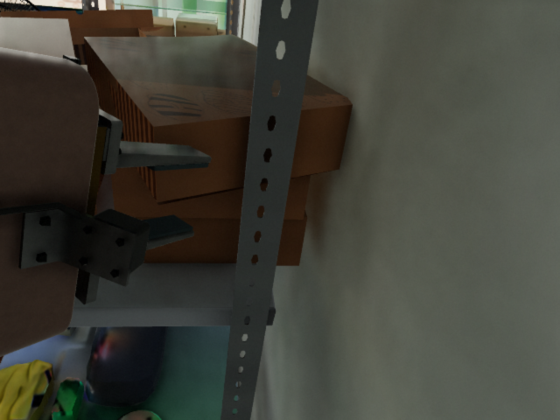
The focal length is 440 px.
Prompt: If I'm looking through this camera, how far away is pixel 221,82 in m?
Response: 0.390 metres

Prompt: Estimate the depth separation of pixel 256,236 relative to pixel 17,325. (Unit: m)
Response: 0.249 metres

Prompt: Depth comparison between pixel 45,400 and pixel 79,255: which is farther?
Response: Pixel 45,400

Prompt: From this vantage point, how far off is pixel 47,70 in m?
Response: 0.176 metres

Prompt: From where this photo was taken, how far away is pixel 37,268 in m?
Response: 0.200 metres

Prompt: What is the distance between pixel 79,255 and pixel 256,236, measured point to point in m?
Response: 0.263 metres

